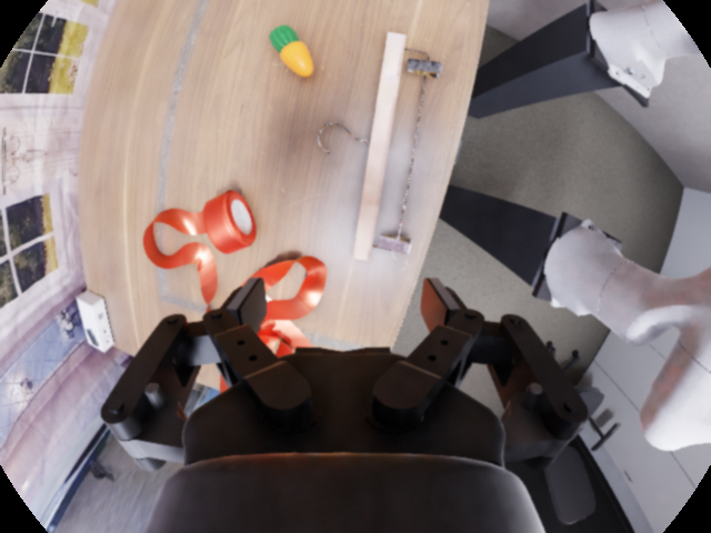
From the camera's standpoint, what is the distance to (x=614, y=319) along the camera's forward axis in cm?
27.2

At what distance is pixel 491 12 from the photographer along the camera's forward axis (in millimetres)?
806

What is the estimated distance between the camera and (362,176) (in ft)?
1.295

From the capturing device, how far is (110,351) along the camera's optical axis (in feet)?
1.840

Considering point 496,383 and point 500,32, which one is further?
point 500,32

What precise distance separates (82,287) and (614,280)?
1067 millimetres

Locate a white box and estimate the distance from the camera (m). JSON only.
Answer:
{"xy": [98, 331], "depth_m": 0.451}

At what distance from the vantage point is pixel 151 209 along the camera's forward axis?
40.4cm

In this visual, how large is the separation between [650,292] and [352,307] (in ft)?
1.517

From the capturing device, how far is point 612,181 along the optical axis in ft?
3.859

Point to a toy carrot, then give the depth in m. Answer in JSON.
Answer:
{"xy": [296, 48], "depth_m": 0.292}

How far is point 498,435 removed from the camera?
0.173ft

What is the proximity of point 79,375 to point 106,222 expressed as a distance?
0.411 m

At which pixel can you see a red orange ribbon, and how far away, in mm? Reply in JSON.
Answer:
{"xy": [228, 217], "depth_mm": 332}

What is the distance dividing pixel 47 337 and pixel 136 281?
282 mm

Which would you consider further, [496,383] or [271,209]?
[271,209]

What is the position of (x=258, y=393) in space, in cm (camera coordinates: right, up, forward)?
(-2.2, -2.9, 5.6)

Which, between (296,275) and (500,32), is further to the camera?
(500,32)

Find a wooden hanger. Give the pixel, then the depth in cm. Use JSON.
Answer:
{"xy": [413, 66], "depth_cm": 32.0}

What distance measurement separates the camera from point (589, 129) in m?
1.078

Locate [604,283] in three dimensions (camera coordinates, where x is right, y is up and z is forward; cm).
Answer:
(36.8, -2.5, 29.8)
